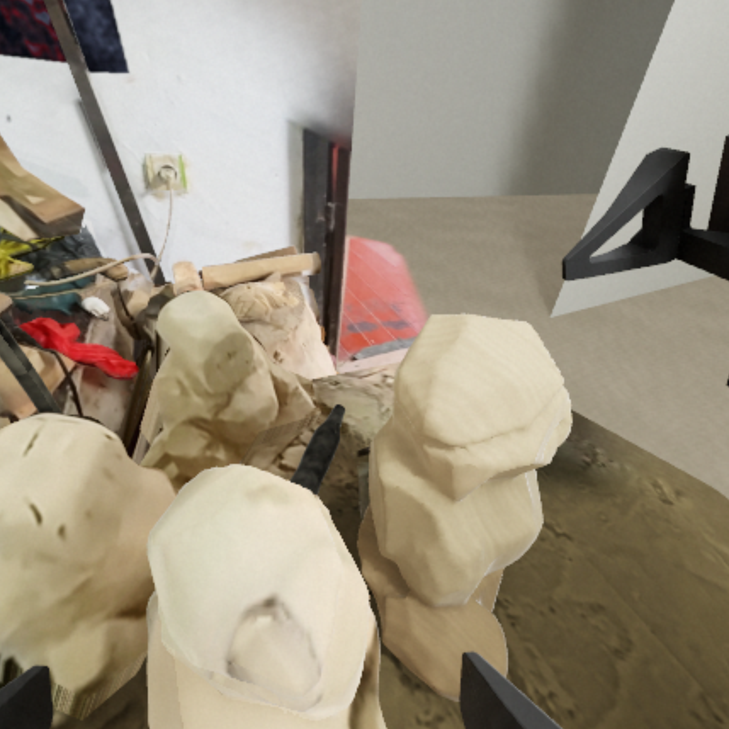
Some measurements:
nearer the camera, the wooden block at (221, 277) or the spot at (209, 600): the spot at (209, 600)
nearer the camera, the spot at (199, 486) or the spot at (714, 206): the spot at (199, 486)
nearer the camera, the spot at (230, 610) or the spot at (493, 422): the spot at (230, 610)
